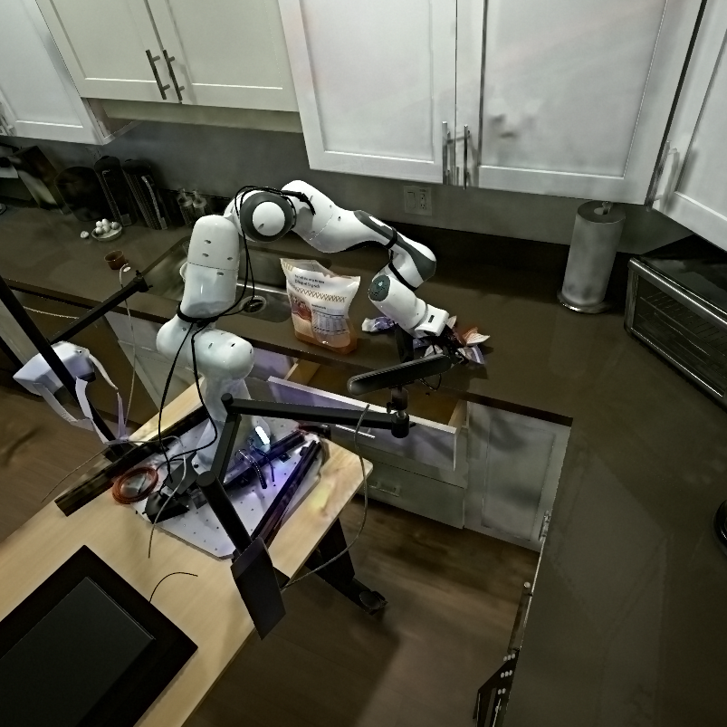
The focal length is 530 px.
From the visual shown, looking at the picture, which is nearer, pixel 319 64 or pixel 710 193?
pixel 710 193

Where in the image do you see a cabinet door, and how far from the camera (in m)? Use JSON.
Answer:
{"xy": [397, 2], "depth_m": 1.160}

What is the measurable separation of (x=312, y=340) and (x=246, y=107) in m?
0.692

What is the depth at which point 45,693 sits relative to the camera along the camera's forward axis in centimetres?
98.3

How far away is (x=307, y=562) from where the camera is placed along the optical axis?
2038mm

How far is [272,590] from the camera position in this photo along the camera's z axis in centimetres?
107.0

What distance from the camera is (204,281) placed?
1.133 meters

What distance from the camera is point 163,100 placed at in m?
1.619

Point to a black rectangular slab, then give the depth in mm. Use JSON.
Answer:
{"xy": [70, 678], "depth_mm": 996}

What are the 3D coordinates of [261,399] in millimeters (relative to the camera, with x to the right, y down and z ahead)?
(-387, 137, 2005)

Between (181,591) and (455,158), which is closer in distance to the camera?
(181,591)

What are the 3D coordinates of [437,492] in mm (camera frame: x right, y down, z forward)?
(271, 468, 1912)

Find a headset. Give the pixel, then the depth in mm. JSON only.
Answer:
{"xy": [78, 357], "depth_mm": 1395}

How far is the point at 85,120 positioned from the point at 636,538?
81.50 inches

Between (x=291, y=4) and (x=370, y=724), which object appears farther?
(x=370, y=724)

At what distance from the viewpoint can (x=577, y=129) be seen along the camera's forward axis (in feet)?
3.865

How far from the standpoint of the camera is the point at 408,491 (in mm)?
1997

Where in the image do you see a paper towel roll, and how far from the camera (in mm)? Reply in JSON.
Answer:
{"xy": [585, 291], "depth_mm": 1586}

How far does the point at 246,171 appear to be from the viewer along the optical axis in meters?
2.080

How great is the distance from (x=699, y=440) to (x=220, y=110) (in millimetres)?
1601

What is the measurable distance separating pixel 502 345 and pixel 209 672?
111.3 centimetres
